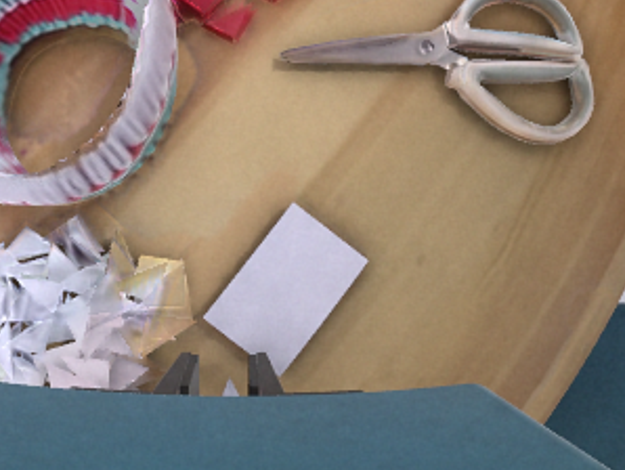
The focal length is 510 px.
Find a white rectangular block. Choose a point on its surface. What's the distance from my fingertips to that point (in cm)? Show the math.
Where the fingertips would meet: pixel (223, 380), depth ≈ 19.3 cm
White rectangular block: pixel (296, 284), depth ≈ 21.2 cm
Forward = object depth − fingertip depth = 21.2 − 19.3 = 1.9 cm
Right of the fingertips ≈ 3.1 cm
Down from the fingertips ≈ -3.6 cm
Distance = √(forward² + right² + down²) = √(1.9² + 3.1² + (-3.6)²) = 5.1 cm
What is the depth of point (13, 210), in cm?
22.6
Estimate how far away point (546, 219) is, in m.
0.22
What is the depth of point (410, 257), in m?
0.22
